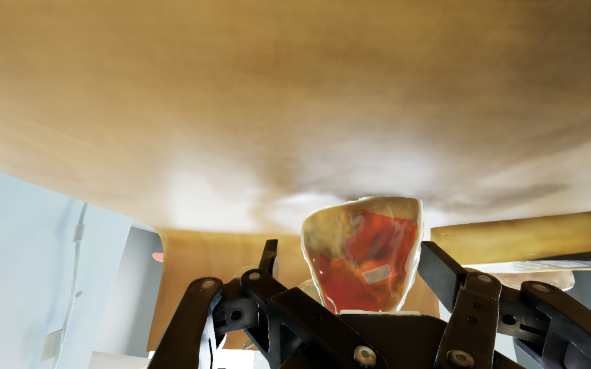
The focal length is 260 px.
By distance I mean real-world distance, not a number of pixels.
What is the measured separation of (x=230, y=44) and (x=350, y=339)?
0.080m

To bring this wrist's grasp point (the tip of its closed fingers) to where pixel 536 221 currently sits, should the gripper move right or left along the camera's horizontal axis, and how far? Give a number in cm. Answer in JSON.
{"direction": "right", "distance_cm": 10.0}

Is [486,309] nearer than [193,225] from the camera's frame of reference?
Yes

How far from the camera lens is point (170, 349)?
0.241 ft

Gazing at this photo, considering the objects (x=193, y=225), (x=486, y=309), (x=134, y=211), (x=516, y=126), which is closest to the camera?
(x=516, y=126)

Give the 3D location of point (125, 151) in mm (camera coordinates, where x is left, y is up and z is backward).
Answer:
(60, 11, -90)

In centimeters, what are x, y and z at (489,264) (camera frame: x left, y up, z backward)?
(-12.0, -5.0, -15.8)

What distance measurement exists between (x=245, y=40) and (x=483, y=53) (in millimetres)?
42

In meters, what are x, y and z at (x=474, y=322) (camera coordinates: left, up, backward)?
(-0.057, -0.044, -0.081)

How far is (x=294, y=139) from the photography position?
76 millimetres

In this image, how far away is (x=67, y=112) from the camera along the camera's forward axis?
67 millimetres

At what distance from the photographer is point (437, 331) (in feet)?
0.277

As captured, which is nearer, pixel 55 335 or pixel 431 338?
pixel 431 338

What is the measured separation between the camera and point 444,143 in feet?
0.245

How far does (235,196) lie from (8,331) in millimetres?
544

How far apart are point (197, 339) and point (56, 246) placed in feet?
1.892

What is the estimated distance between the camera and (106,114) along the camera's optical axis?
0.067 metres

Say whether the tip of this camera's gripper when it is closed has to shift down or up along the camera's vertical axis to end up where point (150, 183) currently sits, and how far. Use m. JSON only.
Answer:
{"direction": "up", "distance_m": 0.042}

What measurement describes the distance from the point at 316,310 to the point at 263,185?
62mm

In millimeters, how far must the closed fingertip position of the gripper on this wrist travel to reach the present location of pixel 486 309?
90

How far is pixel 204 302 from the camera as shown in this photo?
0.093 meters

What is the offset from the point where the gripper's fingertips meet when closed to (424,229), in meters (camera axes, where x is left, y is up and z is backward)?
(-0.073, 0.005, -0.038)

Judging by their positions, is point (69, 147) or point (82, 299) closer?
point (69, 147)

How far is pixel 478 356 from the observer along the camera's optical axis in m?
0.068

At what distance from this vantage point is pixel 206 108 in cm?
6.2

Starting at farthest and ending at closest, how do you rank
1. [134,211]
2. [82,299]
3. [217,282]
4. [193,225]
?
[82,299], [193,225], [134,211], [217,282]

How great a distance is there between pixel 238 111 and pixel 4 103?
0.194 feet
